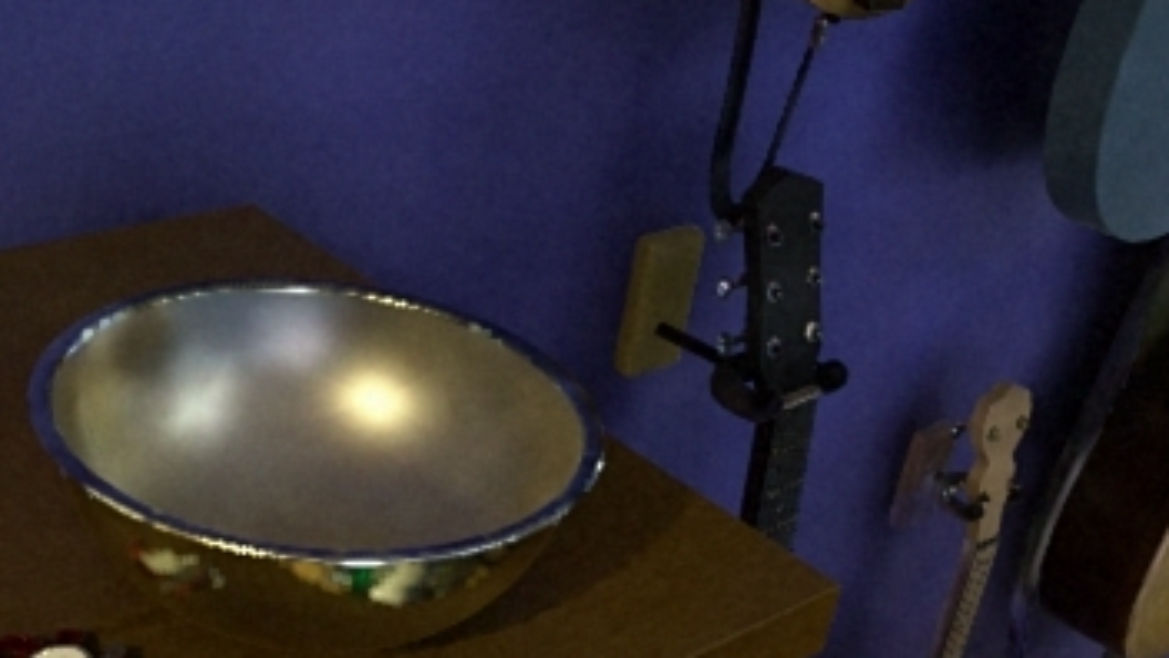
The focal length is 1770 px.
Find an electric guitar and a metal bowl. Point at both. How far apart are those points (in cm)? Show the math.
Electric guitar: pixel (1147, 28), depth ≈ 121.7 cm
Metal bowl: pixel (383, 466), depth ≈ 70.7 cm
Gap in the image plane ≈ 57.4 cm
Depth gap = 121.7 - 70.7 = 51.0 cm
Total distance = sqrt(gap in the image plane^2 + depth gap^2) = sqrt(57.4^2 + 51.0^2) = 76.8 cm
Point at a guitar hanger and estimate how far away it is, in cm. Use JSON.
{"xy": [675, 277], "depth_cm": 121.5}
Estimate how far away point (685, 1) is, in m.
1.114
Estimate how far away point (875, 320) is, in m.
1.476
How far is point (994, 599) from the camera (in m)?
1.967
